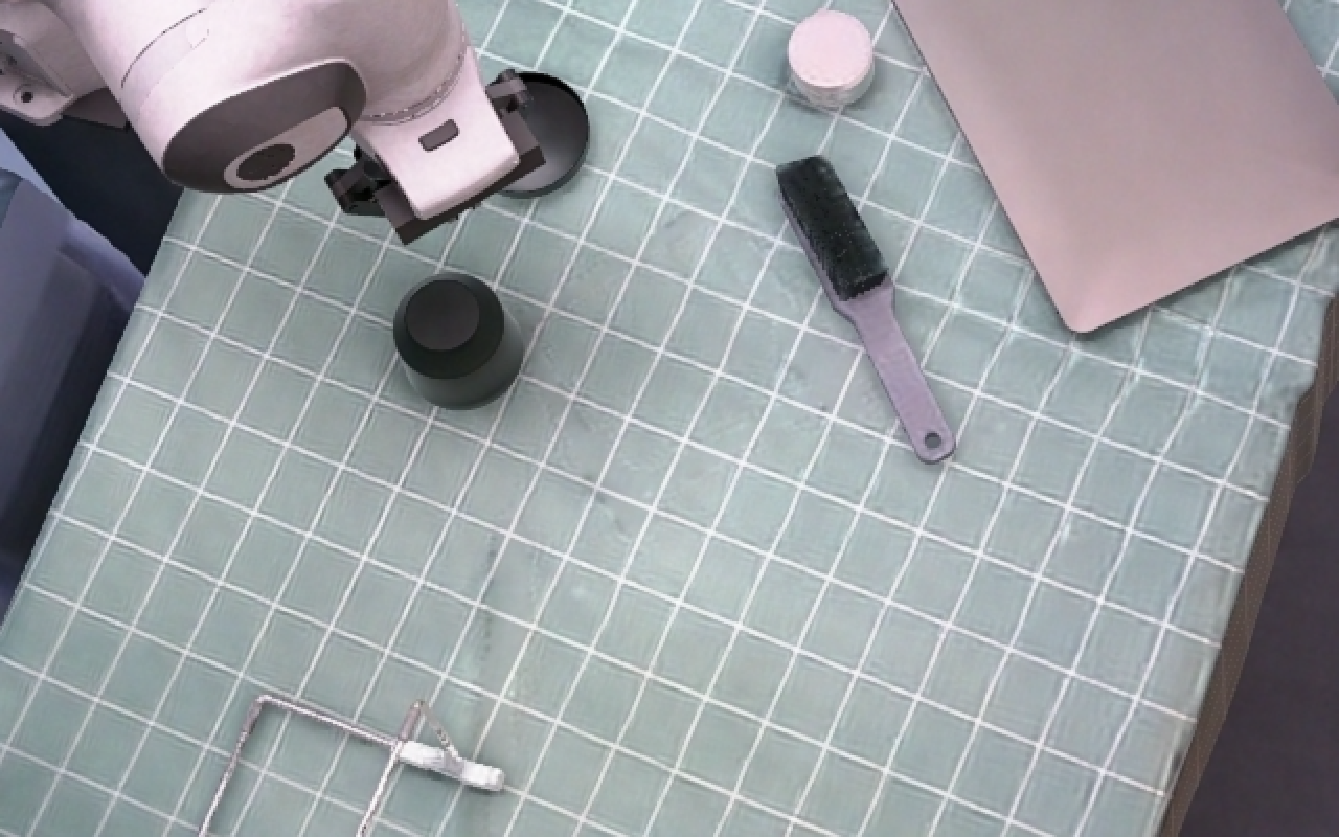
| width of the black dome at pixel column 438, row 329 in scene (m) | 0.07 |
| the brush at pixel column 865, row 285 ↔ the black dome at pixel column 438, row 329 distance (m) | 0.26 |
